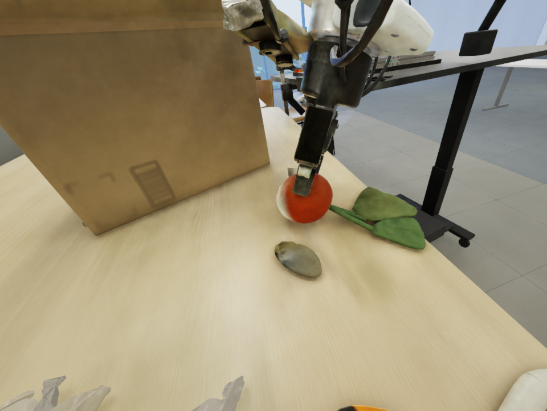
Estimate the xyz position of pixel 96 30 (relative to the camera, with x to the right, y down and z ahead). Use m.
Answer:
(-0.207, -0.209, 0.298)

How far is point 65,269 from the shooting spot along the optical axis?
33.7cm

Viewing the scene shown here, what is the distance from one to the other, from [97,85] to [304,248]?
13.22 inches

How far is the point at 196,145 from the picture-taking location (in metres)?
0.41

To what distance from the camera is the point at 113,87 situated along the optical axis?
326 mm

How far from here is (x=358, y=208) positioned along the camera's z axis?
1.030ft

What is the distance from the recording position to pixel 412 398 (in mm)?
147

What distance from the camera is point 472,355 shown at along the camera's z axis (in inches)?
6.16

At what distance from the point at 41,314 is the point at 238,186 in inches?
11.63

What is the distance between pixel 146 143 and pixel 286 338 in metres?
0.34

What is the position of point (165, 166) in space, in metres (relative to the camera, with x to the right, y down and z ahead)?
(-0.174, -0.064, 0.398)

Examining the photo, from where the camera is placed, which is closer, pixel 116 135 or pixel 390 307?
pixel 390 307

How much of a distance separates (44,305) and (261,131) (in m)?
0.40

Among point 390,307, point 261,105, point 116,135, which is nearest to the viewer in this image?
point 390,307

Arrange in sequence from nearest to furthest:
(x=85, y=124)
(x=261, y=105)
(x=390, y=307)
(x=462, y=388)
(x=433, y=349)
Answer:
(x=462, y=388) < (x=433, y=349) < (x=390, y=307) < (x=85, y=124) < (x=261, y=105)

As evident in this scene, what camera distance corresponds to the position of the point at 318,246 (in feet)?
0.93

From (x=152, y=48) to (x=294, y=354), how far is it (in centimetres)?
41.1

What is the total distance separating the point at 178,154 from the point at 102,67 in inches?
5.38

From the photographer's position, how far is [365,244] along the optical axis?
0.27 metres

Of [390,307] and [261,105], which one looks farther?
[261,105]

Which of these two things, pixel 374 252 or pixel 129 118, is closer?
pixel 374 252

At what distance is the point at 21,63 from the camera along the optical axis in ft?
0.93

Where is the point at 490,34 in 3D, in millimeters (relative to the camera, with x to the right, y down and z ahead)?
(608, -475, 536)
